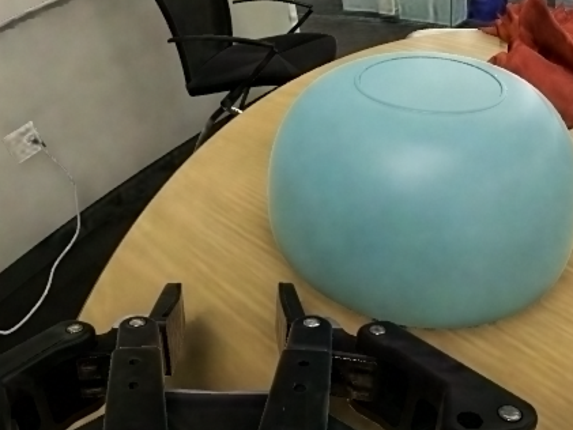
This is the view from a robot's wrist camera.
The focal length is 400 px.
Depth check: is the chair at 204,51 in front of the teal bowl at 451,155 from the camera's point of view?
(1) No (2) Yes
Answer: (1)
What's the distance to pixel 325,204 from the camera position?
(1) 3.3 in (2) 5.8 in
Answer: (2)
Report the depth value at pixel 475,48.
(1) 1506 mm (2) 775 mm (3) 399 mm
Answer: (3)
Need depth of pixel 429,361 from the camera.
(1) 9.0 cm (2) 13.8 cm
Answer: (1)
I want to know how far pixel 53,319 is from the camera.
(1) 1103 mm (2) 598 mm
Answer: (1)
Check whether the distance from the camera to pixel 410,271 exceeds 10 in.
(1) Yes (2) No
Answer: (2)
